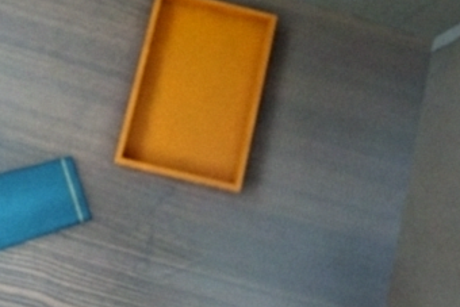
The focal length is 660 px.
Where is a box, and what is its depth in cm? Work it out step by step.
Position in the image: (190, 103)
Edge pixels: (176, 176), (220, 2)
Span in the image = √((220 - 176)² + (176 - 2)²) = 179 px
Real span ≈ 30.7 cm
Depth = focal length · real span / span in the image = 660 · 30.7 / 179 = 113.2 cm
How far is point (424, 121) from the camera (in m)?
1.158
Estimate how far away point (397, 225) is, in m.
1.140
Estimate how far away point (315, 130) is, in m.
1.155
